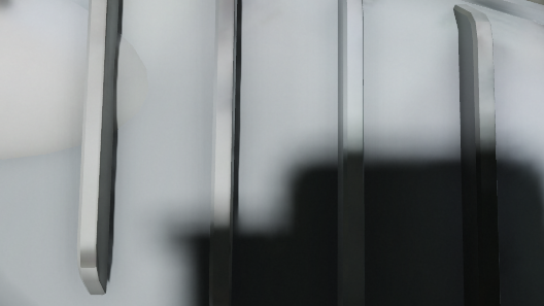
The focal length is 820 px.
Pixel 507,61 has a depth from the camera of 6 inches.
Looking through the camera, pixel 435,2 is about 6 inches away.
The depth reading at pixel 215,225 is 5 inches.
